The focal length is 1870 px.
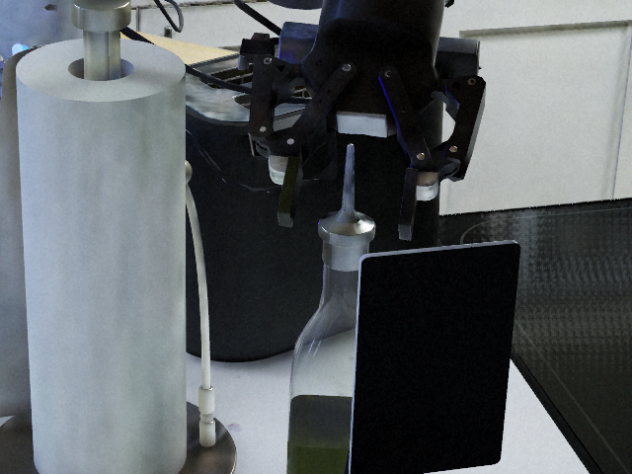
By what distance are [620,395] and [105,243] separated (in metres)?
0.448

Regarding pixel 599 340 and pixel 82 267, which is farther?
pixel 599 340

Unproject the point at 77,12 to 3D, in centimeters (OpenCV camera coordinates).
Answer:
(-14.1, -13.3, 110.4)

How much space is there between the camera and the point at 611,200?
1683 millimetres

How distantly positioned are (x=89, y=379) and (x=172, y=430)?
3.00 inches

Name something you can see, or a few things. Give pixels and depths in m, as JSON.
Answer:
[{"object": "paper towel roll", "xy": [108, 327], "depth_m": 1.159}]

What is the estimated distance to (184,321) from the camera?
1207 millimetres

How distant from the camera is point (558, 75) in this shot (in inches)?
115.64

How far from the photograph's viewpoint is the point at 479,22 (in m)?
2.852

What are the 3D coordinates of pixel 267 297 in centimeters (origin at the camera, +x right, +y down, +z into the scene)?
(-3.6, 4.5, 138.1)

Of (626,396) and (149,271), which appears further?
(626,396)

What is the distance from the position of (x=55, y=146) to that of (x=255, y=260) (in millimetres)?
287

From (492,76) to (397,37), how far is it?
180.4cm

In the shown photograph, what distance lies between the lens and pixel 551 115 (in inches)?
116.80

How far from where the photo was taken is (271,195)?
4.419 feet

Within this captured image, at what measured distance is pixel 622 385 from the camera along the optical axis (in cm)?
139.7

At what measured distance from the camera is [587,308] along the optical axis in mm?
1503

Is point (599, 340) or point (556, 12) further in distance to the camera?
point (556, 12)
